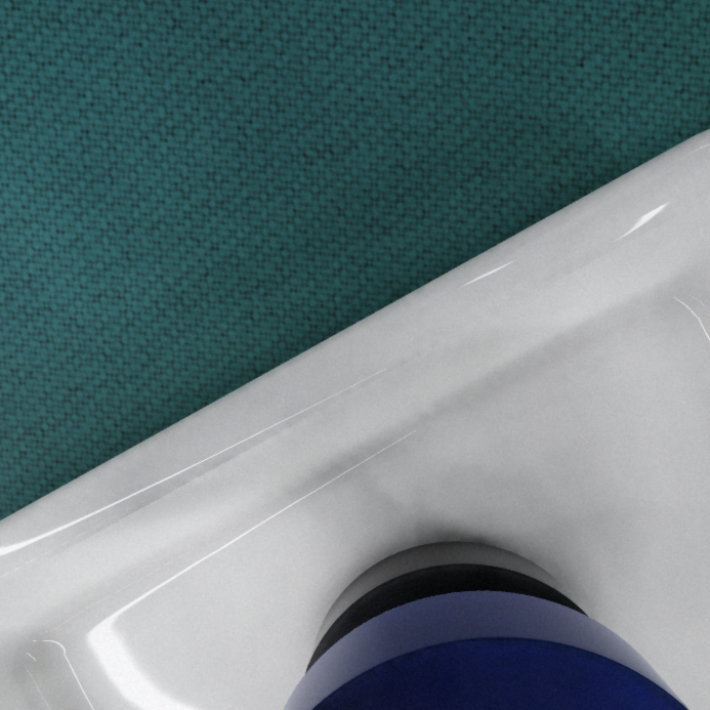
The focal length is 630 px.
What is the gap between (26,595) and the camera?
12.3 cm

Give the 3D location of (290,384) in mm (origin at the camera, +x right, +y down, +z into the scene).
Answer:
(-10, 5, 105)

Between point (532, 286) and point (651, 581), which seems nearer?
point (532, 286)

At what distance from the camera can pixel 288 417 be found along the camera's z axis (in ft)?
0.347

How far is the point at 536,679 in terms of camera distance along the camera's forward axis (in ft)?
0.261

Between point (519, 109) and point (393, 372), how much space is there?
76 mm

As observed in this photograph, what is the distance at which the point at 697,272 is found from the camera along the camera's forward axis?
0.440 feet

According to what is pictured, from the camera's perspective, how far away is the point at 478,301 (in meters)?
0.104

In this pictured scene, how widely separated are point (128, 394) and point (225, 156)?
5.9cm

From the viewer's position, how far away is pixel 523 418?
144 millimetres

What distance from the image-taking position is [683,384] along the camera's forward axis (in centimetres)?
14.3

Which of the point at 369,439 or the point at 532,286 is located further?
the point at 369,439

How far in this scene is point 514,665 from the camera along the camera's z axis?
80 mm

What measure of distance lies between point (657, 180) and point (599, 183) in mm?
46

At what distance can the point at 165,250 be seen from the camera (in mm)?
152

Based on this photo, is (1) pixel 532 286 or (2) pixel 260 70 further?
(2) pixel 260 70

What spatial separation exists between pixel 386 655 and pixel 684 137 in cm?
13.0

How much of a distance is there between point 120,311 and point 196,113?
1.88 inches

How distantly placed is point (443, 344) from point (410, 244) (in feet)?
0.158

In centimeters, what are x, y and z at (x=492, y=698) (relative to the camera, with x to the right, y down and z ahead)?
(1.9, 4.7, 8.0)

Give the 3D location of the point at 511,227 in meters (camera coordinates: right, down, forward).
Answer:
(0.036, -0.028, 0.148)
